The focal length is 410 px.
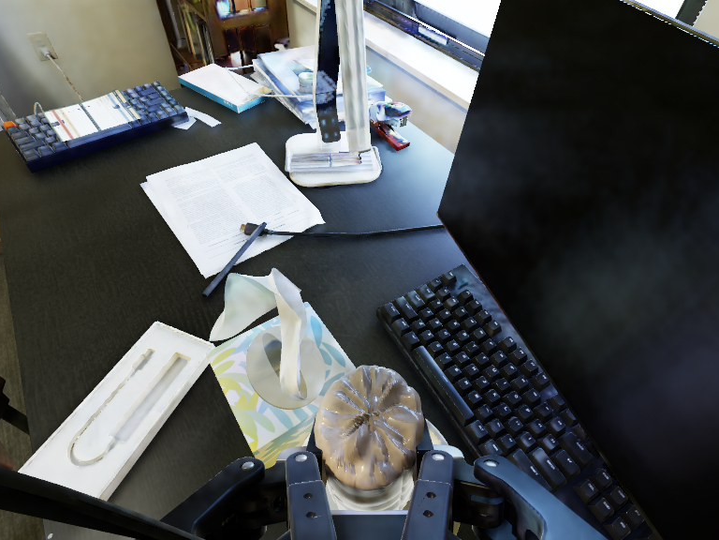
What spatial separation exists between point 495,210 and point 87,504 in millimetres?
440

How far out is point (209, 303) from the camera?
597mm

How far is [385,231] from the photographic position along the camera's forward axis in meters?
0.697

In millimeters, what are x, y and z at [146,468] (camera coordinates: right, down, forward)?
(-228, 212, 451)

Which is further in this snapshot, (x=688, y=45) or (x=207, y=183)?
(x=207, y=183)

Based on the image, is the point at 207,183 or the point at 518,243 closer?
the point at 518,243

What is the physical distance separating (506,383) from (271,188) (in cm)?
52.2

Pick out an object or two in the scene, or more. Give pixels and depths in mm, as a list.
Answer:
- thin flat stick (218, 277): 614 mm
- keyboard (37, 149): 783 mm
- white desk lamp (345, 32): 616 mm
- white printed papers (194, 202): 736 mm
- white shallow tray (149, 398): 499 mm
- wrapped bandage roll (351, 416): 174 mm

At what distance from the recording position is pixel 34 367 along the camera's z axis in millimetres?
525

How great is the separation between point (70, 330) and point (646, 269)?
25.84 inches

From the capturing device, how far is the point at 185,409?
0.494 m

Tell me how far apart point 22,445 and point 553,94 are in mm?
1495

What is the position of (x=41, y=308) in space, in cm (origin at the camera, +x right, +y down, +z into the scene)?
(-43.8, 5.4, 58.4)

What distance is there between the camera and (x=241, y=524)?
0.150 metres

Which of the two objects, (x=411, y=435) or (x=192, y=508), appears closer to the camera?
(x=192, y=508)

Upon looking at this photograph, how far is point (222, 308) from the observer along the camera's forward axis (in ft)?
1.940

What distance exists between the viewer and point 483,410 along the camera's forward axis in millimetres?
465

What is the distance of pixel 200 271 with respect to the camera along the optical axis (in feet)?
2.072
